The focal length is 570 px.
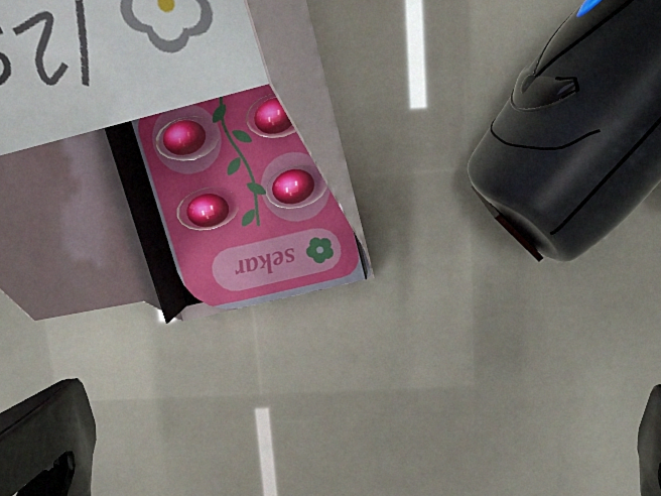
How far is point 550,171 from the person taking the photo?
0.159m

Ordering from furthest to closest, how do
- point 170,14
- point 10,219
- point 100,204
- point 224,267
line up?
point 224,267, point 100,204, point 10,219, point 170,14

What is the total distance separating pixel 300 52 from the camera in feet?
0.469

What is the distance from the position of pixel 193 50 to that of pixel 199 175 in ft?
0.399

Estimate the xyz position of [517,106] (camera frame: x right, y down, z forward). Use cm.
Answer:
(6.0, -4.6, 18.2)

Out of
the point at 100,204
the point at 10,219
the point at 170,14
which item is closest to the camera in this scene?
the point at 170,14

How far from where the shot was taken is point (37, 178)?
6.83 inches

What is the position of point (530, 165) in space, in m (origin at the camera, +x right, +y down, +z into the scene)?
(0.058, -0.024, 0.164)

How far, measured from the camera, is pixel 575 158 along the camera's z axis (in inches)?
6.12

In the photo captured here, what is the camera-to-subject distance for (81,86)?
103 millimetres

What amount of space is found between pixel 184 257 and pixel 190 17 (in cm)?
13.9

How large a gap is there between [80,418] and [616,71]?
151mm

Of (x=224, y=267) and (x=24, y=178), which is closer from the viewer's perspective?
(x=24, y=178)

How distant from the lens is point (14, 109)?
10.5 cm

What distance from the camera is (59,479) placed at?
0.095 m

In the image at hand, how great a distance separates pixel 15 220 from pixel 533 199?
144mm

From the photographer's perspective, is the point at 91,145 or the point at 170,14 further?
the point at 91,145

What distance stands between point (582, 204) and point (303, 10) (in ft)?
0.326

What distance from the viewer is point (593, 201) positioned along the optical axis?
6.26 inches

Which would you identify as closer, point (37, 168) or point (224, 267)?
point (37, 168)

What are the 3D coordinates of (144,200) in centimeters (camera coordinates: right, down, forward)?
(-7.2, -1.9, 22.4)

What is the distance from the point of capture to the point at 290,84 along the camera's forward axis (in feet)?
0.389

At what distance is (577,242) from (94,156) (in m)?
0.164
